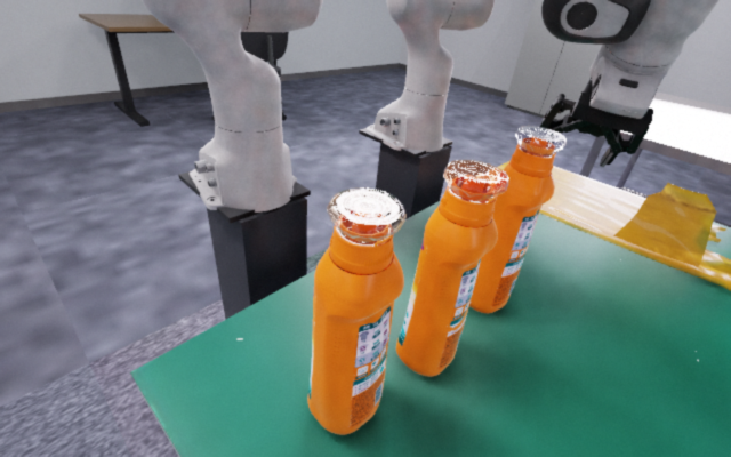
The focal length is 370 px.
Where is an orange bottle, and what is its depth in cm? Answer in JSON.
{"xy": [471, 233], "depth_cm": 37.2}
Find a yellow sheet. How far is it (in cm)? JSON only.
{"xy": [679, 223], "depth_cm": 77.5}
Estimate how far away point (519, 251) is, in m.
0.543
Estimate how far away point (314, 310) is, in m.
0.339
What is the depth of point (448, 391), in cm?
48.6
